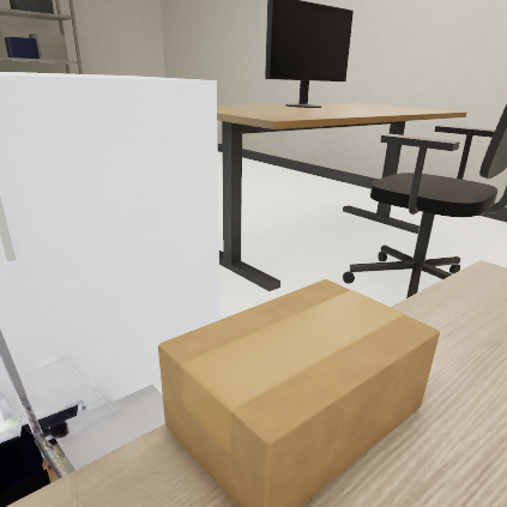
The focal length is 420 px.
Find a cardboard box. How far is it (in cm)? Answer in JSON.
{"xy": [297, 388], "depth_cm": 21.4}
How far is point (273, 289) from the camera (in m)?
1.936
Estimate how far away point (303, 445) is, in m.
0.202
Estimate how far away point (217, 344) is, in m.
0.247
